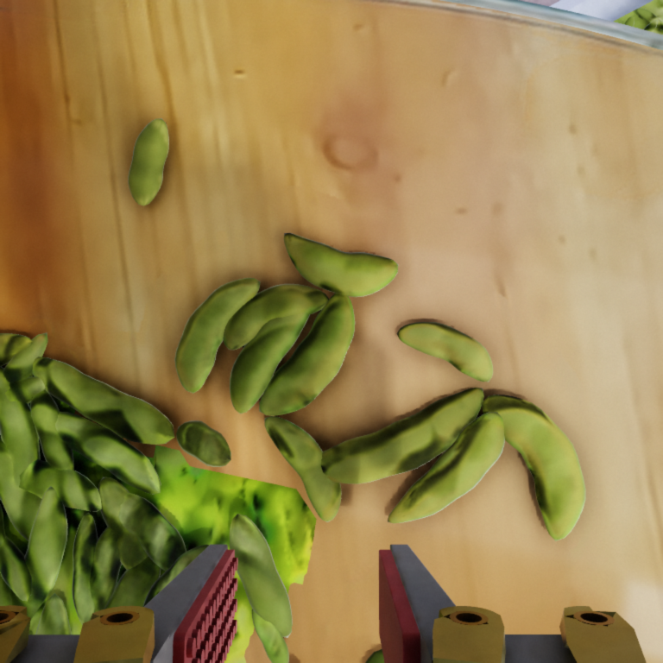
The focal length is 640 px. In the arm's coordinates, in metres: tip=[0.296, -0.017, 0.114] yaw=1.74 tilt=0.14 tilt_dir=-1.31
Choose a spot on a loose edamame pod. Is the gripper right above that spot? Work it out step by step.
Loose edamame pod: at (426, 499)
Spot straight below the gripper: (340, 532)
Offset right in the image ≈ 0.030 m
Offset up in the image ≈ 0.014 m
Image right, in the arm's axes = (cos(yaw), sin(yaw)) = (cos(1.74), sin(1.74)) = (-0.168, 0.986)
Image up, in the arm's axes = (-sin(yaw), cos(yaw)) = (-0.986, -0.168)
Move = offset right × image right + offset up × image up = 0.030 × (-0.168, 0.986) + 0.014 × (-0.986, -0.168) = (-0.019, 0.027) m
Goal = tip + move = (0.296, -0.017) + (-0.019, 0.027) = (0.277, 0.010) m
Distance to move = √((-0.019)² + 0.027²) = 0.033 m
Lined up (within 0.02 m)? 0.033 ≥ 0.02, so no
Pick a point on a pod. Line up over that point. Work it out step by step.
Pod: at (22, 425)
Spot straight below the gripper: (340, 532)
Offset right in the image ≈ -0.112 m
Offset up in the image ≈ 0.036 m
Image right, in the arm's axes = (cos(yaw), sin(yaw)) = (cos(1.74), sin(1.74)) = (-0.168, 0.986)
Image up, in the arm's axes = (-sin(yaw), cos(yaw)) = (-0.986, -0.168)
Move = offset right × image right + offset up × image up = -0.112 × (-0.168, 0.986) + 0.036 × (-0.986, -0.168) = (-0.017, -0.116) m
Goal = tip + move = (0.296, -0.017) + (-0.017, -0.116) = (0.279, -0.133) m
Distance to move = √((-0.017)² + (-0.116)²) = 0.117 m
Lined up before the move (within 0.02 m)? 0.117 ≥ 0.02, so no
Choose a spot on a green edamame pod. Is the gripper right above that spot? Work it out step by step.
Green edamame pod: at (152, 176)
Spot straight below the gripper: (340, 532)
Offset right in the image ≈ -0.069 m
Offset up in the image ≈ 0.127 m
Image right, in the arm's axes = (cos(yaw), sin(yaw)) = (cos(1.74), sin(1.74)) = (-0.168, 0.986)
Image up, in the arm's axes = (-sin(yaw), cos(yaw)) = (-0.986, -0.168)
Move = offset right × image right + offset up × image up = -0.069 × (-0.168, 0.986) + 0.127 × (-0.986, -0.168) = (-0.114, -0.089) m
Goal = tip + move = (0.296, -0.017) + (-0.114, -0.089) = (0.182, -0.106) m
Distance to move = √((-0.114)² + (-0.089)²) = 0.145 m
Lined up (within 0.02 m)? 0.145 ≥ 0.02, so no
